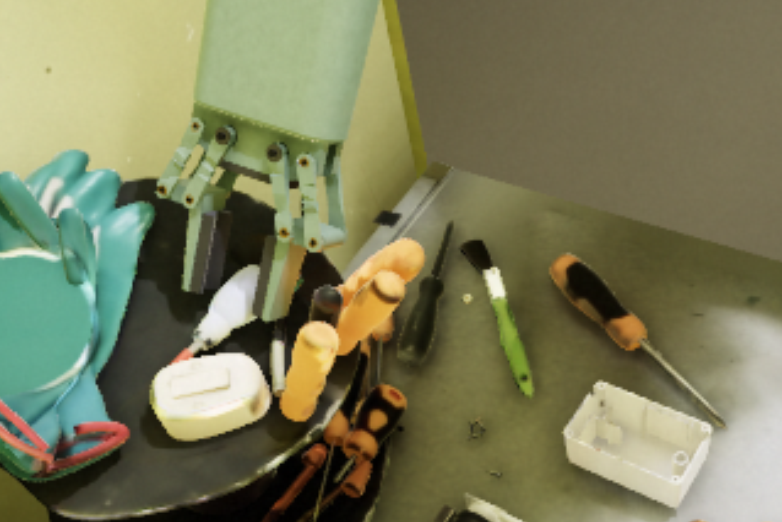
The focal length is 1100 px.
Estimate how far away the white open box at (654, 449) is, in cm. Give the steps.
Physical span ≈ 9.6 cm
Edge pixels: (573, 414), (698, 469)
Span in pixels = √((698 − 573)² + (469 − 414)²) = 137 px
Depth = focal length × physical span ÷ span in pixels = 1100 × 9.6 ÷ 137 = 77.1 cm
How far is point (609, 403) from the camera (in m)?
0.817
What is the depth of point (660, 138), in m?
2.300
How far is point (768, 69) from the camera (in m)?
2.416
